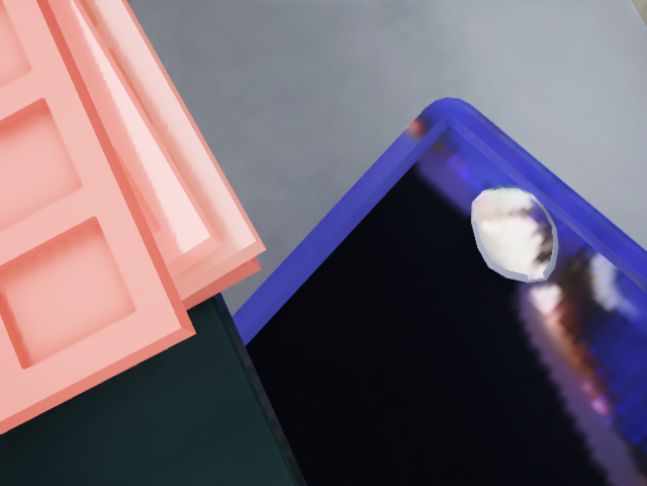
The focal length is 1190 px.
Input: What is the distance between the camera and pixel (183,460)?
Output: Estimated at 64.6cm.
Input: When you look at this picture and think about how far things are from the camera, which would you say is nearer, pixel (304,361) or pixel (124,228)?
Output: I'd say pixel (124,228).
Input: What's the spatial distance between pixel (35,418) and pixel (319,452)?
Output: Close to 34.6cm.
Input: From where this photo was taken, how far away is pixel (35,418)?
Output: I'd say 66.6cm.
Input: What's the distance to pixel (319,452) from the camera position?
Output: The camera is 96.6cm from pixel (319,452).
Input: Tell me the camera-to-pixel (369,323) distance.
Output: I'd estimate 97.9cm.
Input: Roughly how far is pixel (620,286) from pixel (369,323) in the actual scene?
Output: About 20.4cm apart.
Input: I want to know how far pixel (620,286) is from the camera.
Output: Maybe 94.7cm.
